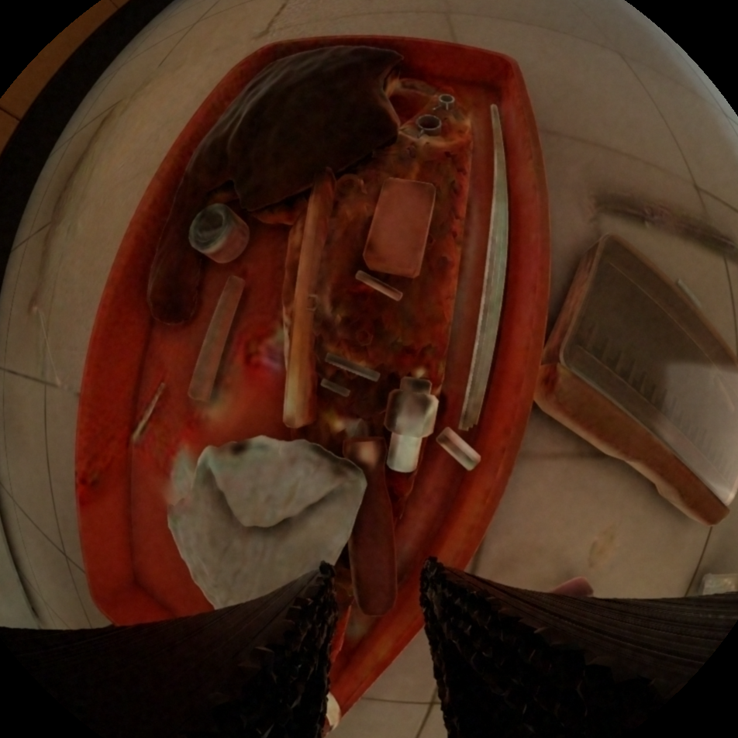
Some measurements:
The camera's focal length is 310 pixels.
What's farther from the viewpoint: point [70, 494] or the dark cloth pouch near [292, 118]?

It would be point [70, 494].

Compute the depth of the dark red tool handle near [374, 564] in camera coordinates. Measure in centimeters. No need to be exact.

About 11 cm from the camera.

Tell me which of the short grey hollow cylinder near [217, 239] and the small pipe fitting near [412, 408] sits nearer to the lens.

Should be the small pipe fitting.

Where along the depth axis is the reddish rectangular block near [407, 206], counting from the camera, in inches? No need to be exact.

Somewhere near 4 in.

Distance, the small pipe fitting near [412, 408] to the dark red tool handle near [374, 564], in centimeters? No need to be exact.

Looks like 7 cm.

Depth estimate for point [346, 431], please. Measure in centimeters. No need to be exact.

Around 13 cm.

